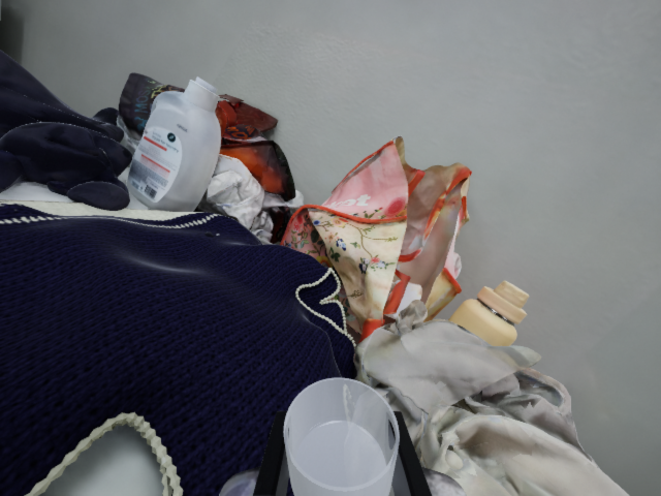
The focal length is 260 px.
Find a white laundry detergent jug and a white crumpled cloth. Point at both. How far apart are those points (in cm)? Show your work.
White laundry detergent jug: at (189, 144), depth ≈ 51.2 cm
White crumpled cloth: at (224, 183), depth ≈ 58.7 cm
Difference across the image ≈ 7.1 cm
Depth difference = 58.7 − 51.2 = 7.5 cm
Total distance = √(difference across the image² + depth difference²) = √(7.1² + 7.5²) = 10.3 cm
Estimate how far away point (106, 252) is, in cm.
31.8
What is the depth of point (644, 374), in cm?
59.8
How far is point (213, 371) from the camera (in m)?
0.232
